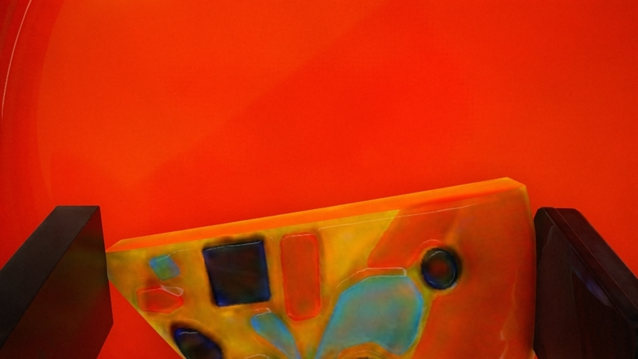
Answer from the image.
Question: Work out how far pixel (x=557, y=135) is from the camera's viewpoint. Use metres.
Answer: 0.158 m

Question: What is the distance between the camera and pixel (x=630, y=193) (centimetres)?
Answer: 16.0 cm

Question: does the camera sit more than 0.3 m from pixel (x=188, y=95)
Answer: no

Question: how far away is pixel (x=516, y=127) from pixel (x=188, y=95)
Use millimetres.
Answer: 74 mm

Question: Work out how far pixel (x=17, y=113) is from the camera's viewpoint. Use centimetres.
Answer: 15.7 cm

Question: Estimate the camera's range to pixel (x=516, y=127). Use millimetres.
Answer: 157 mm

